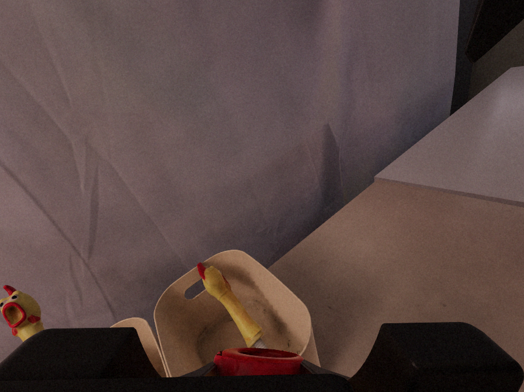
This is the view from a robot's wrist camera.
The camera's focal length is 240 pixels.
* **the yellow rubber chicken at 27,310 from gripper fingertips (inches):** 15
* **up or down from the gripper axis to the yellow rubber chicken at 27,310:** down
